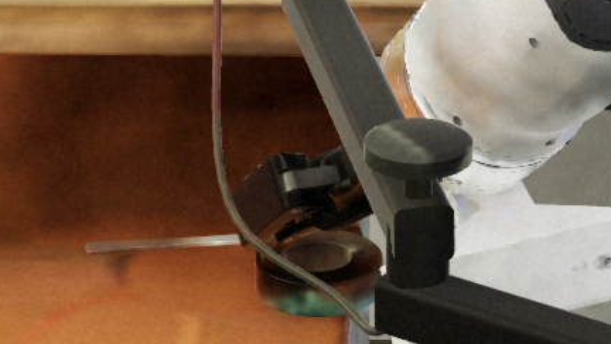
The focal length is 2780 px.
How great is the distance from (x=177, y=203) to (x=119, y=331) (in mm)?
153

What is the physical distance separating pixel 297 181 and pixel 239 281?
16.8cm

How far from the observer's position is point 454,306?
93.6 cm

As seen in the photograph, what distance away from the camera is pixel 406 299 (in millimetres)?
947

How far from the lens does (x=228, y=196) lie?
47.39 inches

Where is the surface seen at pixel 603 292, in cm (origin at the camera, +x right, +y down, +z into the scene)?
(13.4, 5.4, 125.3)

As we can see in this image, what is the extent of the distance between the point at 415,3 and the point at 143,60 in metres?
0.379

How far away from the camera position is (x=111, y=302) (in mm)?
1428

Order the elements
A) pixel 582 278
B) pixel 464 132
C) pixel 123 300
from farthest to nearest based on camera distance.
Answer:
pixel 123 300 → pixel 582 278 → pixel 464 132

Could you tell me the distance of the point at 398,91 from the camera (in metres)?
1.208

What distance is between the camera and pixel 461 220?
123.1cm

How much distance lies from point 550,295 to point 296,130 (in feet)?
1.333

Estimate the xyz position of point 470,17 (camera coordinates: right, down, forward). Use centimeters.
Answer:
(6.7, -6.3, 113.2)

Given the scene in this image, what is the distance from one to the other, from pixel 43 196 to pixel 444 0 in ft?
1.459

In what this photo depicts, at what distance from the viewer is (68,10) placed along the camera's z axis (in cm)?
138.6

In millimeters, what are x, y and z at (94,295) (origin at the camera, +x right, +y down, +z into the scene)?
(-109, 63, 1435)

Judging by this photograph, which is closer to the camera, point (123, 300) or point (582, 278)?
point (582, 278)

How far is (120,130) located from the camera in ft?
5.337

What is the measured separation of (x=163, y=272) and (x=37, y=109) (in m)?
0.233

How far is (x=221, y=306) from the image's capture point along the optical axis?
142.2 centimetres

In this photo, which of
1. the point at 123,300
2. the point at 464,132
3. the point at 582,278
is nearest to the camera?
the point at 464,132

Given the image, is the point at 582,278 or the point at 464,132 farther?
the point at 582,278
